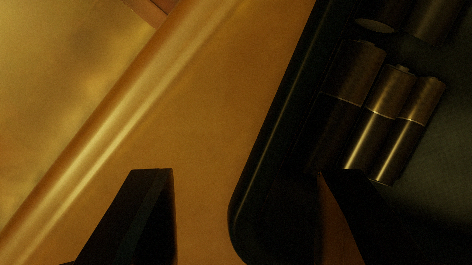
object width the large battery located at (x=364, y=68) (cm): 1.5
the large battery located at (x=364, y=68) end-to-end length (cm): 4.9
